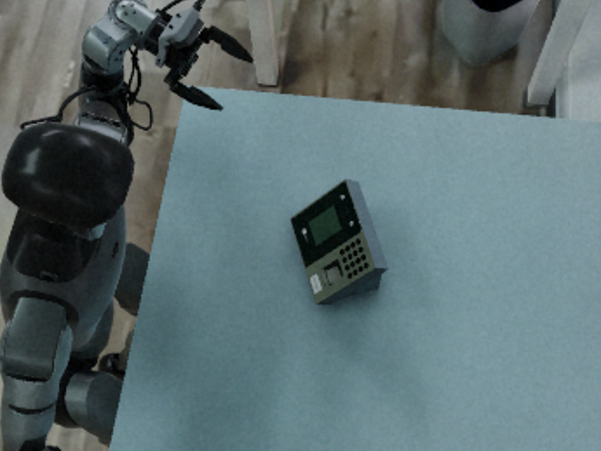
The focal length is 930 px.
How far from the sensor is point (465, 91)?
2476mm

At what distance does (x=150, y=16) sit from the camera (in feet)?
4.22

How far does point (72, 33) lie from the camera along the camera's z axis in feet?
8.50

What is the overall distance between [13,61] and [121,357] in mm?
971

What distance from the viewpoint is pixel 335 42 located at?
2.55 metres

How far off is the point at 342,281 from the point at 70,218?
1.691 feet

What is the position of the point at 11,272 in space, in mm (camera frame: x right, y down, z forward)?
(-352, 57, 1119)

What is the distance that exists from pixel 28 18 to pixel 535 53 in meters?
1.41

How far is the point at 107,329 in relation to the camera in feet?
4.91

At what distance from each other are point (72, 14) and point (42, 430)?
1736mm

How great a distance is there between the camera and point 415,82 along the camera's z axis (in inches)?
98.08

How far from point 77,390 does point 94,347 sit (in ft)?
0.24

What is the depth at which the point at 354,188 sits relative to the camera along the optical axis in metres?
1.42

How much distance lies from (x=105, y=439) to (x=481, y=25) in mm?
1399

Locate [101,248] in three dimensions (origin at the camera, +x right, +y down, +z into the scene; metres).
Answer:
(-0.250, 0.028, 1.163)

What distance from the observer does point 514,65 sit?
8.213 ft

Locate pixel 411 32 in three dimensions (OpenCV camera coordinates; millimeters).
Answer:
(302, -527, 2556)

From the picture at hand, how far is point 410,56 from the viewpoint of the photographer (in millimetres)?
2525
